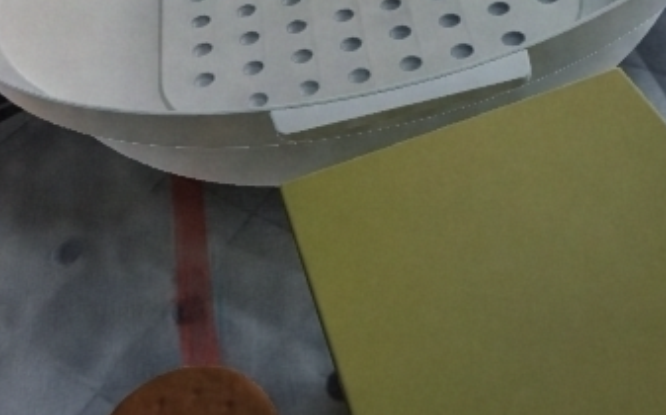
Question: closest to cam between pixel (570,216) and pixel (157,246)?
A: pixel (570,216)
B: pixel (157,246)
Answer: A

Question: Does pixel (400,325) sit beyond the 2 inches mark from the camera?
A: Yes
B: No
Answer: A

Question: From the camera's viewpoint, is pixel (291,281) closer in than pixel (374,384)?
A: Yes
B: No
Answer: B

